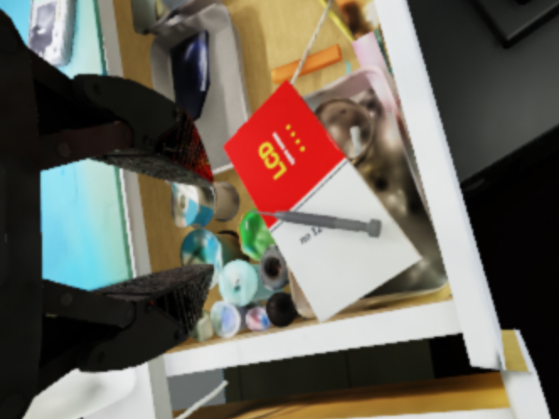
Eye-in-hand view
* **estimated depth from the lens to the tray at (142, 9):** 46 cm
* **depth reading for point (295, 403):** 29 cm
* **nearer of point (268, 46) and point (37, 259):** Point (37, 259)
